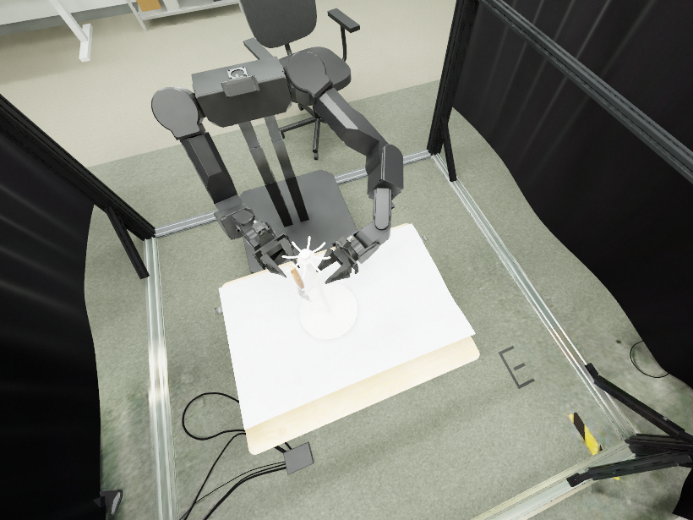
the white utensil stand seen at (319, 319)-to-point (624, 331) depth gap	1.4 ft
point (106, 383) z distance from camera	5.5 ft
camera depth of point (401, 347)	3.4 ft
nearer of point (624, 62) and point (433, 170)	Point (624, 62)
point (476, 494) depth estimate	4.2 ft
